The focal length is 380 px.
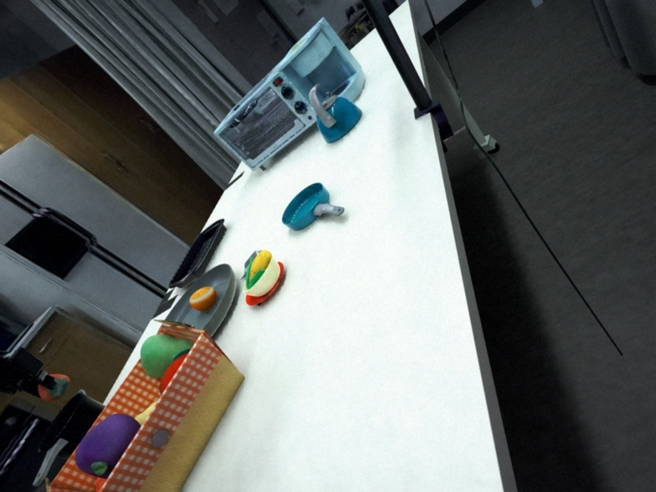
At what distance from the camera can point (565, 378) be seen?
981mm

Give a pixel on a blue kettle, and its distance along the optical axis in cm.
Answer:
[337,128], 94.0 cm

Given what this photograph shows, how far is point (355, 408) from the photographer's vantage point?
37.8 cm

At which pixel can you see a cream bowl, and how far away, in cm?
(261, 290), 64.1 cm

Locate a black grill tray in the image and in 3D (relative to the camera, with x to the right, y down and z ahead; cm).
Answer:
(191, 262), at (-41.2, 5.1, 115.1)

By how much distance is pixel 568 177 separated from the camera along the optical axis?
1.39m

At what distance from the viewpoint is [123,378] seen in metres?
0.92

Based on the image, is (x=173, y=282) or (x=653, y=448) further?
(x=173, y=282)

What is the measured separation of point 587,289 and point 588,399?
0.32m

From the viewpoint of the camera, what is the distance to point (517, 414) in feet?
3.29

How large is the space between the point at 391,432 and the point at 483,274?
115.7 centimetres

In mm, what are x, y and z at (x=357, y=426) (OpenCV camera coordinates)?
(28, 172, 362)

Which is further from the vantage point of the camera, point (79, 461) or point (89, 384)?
point (89, 384)

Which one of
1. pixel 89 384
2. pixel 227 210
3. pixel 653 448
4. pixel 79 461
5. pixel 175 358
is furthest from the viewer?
pixel 89 384

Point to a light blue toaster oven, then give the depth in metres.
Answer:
(323, 54), 1.024 metres

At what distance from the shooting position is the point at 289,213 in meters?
0.82

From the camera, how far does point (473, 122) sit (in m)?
1.70

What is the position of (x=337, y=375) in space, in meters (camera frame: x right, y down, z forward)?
(0.011, 0.145, 0.424)

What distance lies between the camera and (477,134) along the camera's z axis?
173.6 cm

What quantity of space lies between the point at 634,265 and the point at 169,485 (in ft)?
3.97

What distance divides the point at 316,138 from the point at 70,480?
941 millimetres

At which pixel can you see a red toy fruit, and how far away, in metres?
[59, 388], 0.762 metres

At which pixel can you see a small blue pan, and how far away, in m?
(317, 195), 0.811 m
